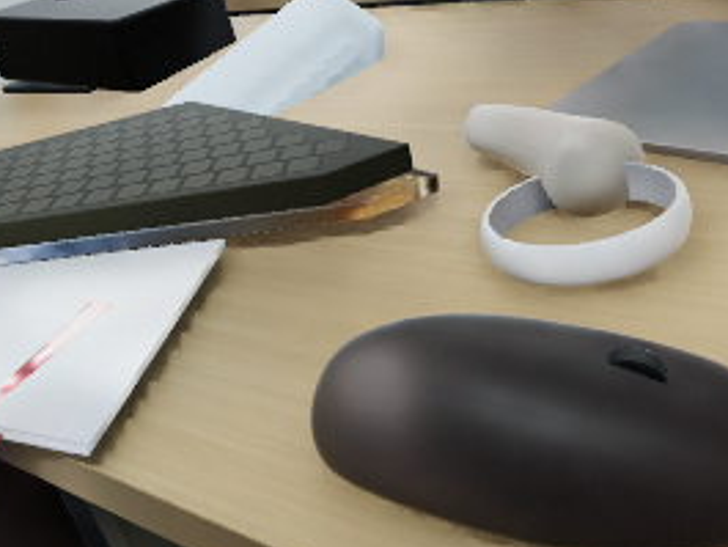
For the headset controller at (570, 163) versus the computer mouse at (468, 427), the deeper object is the headset controller.
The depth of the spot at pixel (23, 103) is 770 mm.
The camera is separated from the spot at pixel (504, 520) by 209 mm.
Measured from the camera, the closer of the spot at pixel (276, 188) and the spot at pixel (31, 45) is the spot at pixel (276, 188).
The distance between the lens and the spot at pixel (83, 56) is 720 mm.
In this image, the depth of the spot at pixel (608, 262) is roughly 303 mm.
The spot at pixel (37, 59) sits 761 mm from the camera.
